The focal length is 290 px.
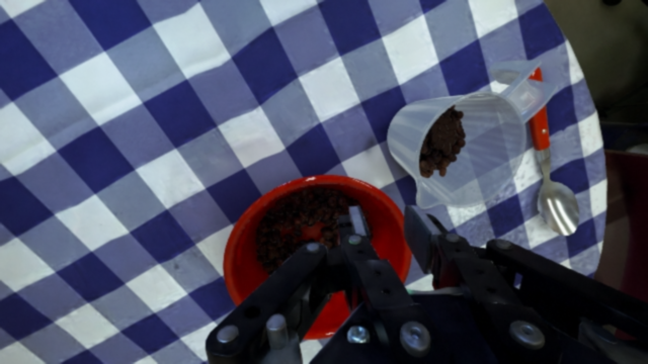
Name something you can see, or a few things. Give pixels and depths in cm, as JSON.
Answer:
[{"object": "clear measuring cup", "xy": [481, 155], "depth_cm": 24.1}, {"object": "spoon", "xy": [549, 203], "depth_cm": 32.8}]

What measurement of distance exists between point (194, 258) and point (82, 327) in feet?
0.444

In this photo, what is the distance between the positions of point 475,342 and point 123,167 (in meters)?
0.279

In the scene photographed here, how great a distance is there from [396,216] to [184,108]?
20.0cm

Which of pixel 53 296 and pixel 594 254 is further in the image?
pixel 594 254

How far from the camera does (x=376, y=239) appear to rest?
0.292 metres

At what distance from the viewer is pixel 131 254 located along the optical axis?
0.894 ft

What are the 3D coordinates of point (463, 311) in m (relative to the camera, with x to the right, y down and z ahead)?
(0.041, 0.038, 0.084)

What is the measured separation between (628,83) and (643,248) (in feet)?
3.359

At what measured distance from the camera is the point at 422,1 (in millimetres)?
243

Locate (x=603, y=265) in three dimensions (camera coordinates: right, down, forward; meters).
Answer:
(0.602, 0.180, 0.614)

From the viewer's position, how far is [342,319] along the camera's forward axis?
279mm

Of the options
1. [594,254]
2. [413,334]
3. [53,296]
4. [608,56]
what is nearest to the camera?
[413,334]

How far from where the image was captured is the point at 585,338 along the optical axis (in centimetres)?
8.3

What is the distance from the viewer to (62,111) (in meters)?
0.226

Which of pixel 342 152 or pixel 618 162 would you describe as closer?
pixel 342 152

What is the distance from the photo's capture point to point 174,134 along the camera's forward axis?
0.245 m

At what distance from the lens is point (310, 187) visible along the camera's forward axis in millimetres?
265
